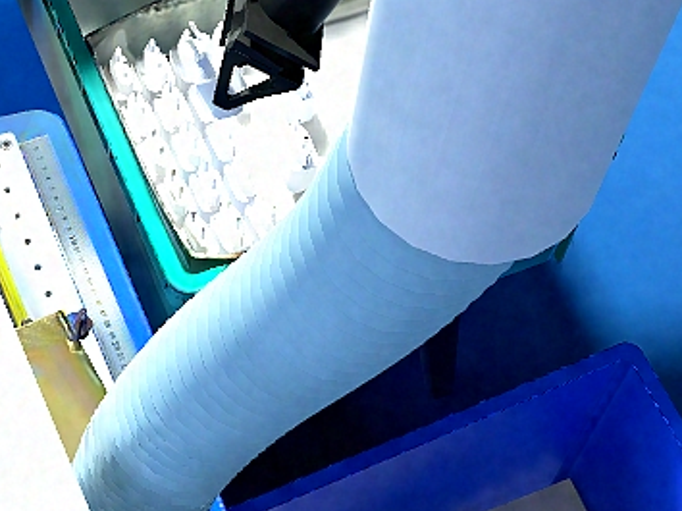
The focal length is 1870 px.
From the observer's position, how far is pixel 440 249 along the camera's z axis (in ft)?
2.30

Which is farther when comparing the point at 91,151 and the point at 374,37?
the point at 91,151

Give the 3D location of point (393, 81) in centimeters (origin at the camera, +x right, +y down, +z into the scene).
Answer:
(1.8, -5.9, 63.3)

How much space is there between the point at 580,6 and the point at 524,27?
20mm

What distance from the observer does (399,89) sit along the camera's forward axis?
2.074 feet

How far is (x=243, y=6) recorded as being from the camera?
56.01 inches

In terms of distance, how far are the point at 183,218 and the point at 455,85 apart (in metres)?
1.00

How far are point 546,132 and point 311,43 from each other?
2.664 ft

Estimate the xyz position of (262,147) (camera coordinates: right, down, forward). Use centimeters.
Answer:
(-7.0, -9.6, 167.1)

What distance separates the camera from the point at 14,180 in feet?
5.03

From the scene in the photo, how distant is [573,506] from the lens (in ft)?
7.17

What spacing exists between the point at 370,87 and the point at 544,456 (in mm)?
1500

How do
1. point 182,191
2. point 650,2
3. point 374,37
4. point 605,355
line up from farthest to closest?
1. point 605,355
2. point 182,191
3. point 374,37
4. point 650,2

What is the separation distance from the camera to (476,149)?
0.63 metres

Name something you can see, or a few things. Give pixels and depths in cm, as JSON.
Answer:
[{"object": "metal ruler strip", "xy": [108, 311], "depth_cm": 149.9}, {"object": "yellow bar", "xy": [4, 272], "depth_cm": 148.4}]

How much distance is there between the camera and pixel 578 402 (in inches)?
78.04

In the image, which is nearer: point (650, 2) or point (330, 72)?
point (650, 2)

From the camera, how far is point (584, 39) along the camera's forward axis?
0.57 meters
